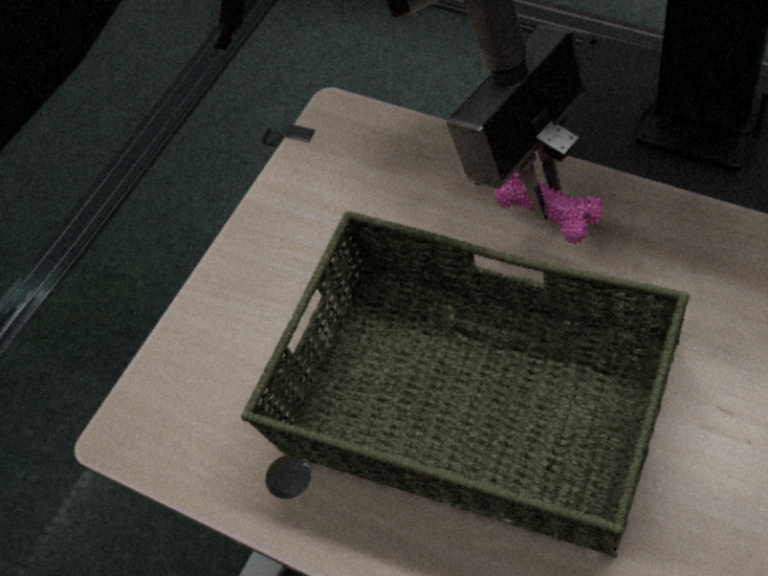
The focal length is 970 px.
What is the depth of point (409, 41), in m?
2.212
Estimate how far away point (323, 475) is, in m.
1.039
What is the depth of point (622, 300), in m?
1.011
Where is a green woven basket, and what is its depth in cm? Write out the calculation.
Position in the image: (439, 255)
Edges: (425, 497), (501, 251)
Span in the image = √((501 − 425)² + (497 − 251)²) = 257 px
Actual span ≈ 26.4 cm
Distance from the camera = focal length × actual span / span in the image = 970 × 26.4 / 257 = 99.6 cm
